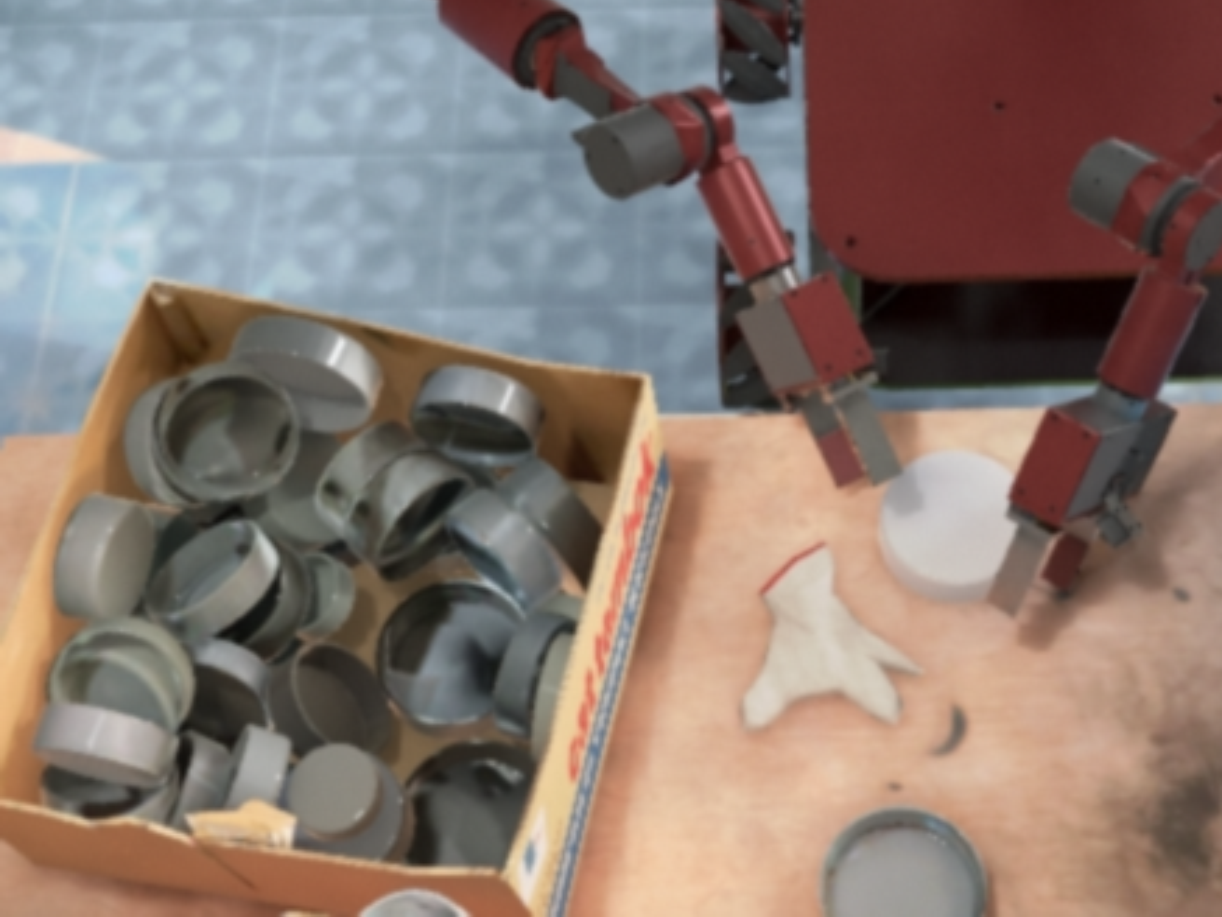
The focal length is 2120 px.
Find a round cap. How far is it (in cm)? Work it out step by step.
Position in the image: (90, 549)
Endpoints: (90, 623), (115, 497)
Size in pixels = sqrt((115 - 90)^2 + (623 - 497)^2) = 128 px
Physical size: about 9.0 cm
Depth = focal length * physical size / size in pixels = 2120 * 9.0 / 128 = 149.1 cm
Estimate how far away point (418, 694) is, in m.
1.60
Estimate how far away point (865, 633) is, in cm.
160.5
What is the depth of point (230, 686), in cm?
156.0
